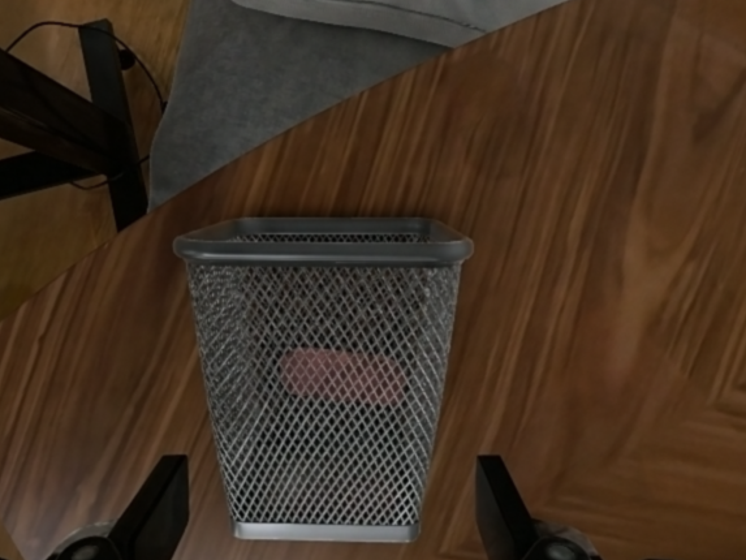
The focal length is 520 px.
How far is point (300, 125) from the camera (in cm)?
25.9
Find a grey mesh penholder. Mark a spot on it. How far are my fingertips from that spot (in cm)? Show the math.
Where the fingertips would meet: at (332, 460), depth ≈ 16.7 cm
Grey mesh penholder: at (383, 504), depth ≈ 20.3 cm
Forward = object depth − fingertip depth = 20.3 − 16.7 = 3.6 cm
Right of the fingertips ≈ 1.9 cm
Down from the fingertips ≈ 3.3 cm
Straight-line distance = √(forward² + right² + down²) = √(3.6² + 1.9² + 3.3²) = 5.2 cm
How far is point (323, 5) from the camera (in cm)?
66.7
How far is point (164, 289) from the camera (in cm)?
25.7
